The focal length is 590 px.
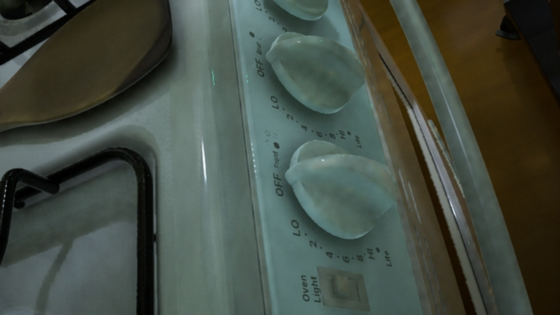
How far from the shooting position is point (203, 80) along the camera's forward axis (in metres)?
0.28

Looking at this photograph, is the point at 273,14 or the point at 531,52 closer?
the point at 273,14

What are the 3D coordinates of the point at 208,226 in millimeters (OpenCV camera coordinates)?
(-29, 27, 235)

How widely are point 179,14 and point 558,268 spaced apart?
3.075ft

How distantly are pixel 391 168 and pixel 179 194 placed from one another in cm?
16.9

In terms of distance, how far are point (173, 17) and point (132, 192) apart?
91 mm

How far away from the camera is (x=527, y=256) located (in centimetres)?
105.7

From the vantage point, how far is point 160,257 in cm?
23.4

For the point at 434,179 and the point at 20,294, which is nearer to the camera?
the point at 20,294

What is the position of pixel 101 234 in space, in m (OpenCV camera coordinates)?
(-0.088, 0.038, 0.293)

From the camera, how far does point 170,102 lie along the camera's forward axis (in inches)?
10.72

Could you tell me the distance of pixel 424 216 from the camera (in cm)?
41.0

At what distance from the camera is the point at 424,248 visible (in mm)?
369

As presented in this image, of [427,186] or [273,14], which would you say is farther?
[427,186]

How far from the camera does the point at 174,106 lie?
27.0cm

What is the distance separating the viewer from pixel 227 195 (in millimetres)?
246

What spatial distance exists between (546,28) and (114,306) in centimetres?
101.5
